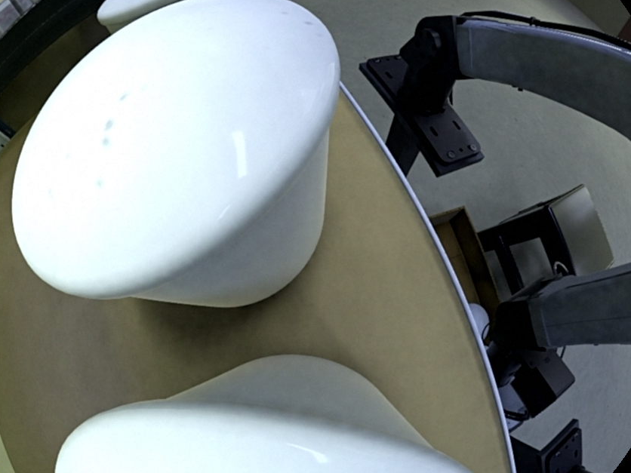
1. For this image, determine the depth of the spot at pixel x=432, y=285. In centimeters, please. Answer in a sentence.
Judging by eye, the spot at pixel x=432, y=285 is 11.0 cm from the camera.
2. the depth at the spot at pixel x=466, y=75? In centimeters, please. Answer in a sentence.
The camera sees the spot at pixel x=466, y=75 at a depth of 19.0 cm.
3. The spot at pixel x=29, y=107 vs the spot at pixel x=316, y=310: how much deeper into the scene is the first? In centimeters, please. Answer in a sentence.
The distance from the camera to the spot at pixel x=29, y=107 minus the distance to the spot at pixel x=316, y=310 comes out to 12.3 cm.
